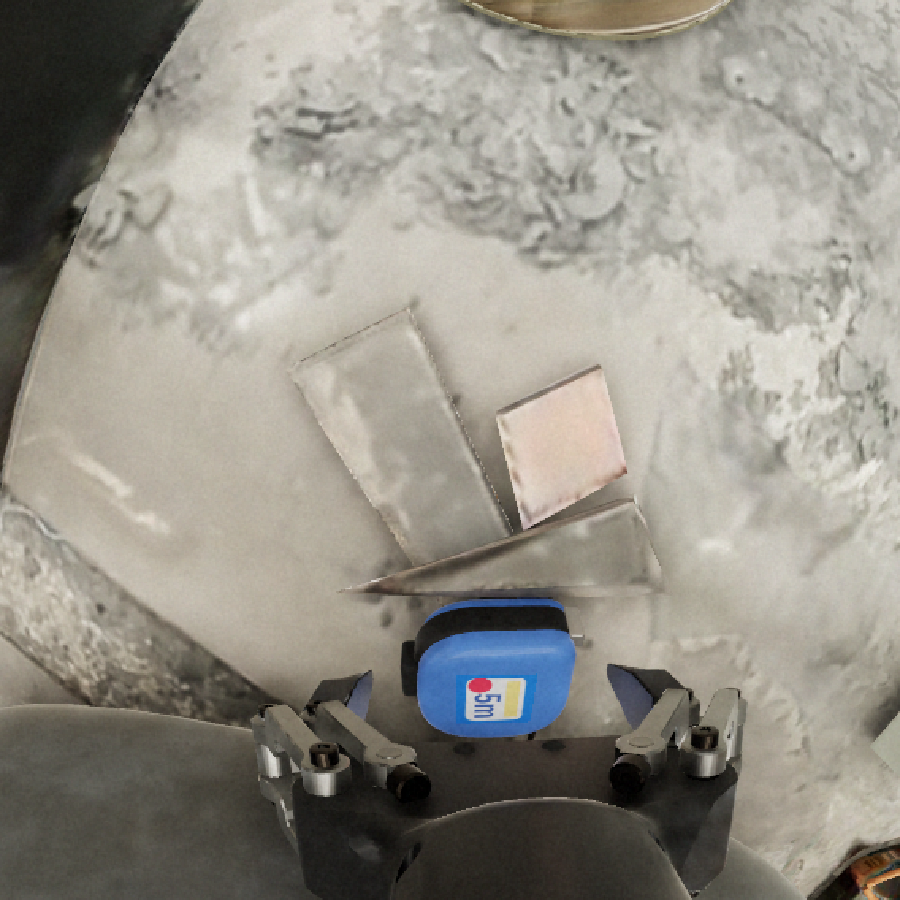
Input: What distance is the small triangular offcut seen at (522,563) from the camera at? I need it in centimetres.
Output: 22.8 cm.
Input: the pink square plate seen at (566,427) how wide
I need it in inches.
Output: 1.7 in.
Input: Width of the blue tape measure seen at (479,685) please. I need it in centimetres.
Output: 6.5 cm.
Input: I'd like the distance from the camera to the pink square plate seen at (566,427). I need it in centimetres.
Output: 23.0 cm.
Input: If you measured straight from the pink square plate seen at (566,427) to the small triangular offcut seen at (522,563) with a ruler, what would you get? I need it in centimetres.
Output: 5.3 cm.
